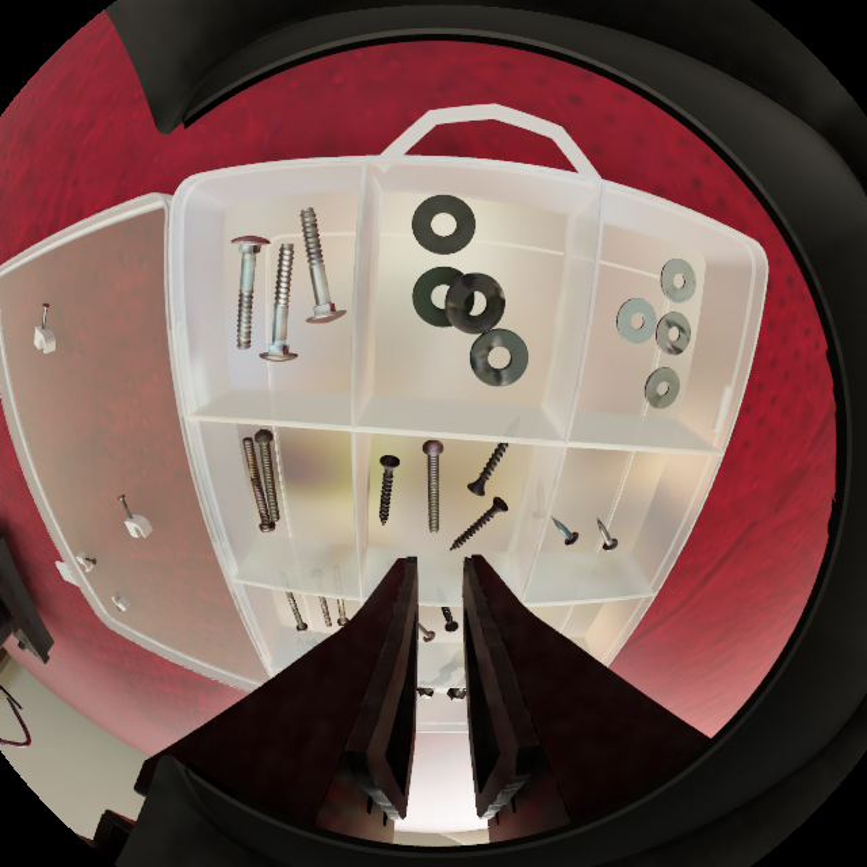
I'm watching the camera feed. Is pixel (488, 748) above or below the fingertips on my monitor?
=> below
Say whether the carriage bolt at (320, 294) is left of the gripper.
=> yes
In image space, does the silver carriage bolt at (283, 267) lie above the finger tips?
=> yes
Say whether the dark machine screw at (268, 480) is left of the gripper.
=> yes
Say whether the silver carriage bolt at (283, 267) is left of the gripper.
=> yes
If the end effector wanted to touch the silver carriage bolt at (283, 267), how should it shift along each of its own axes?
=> 41 mm left, 79 mm up, 23 mm forward
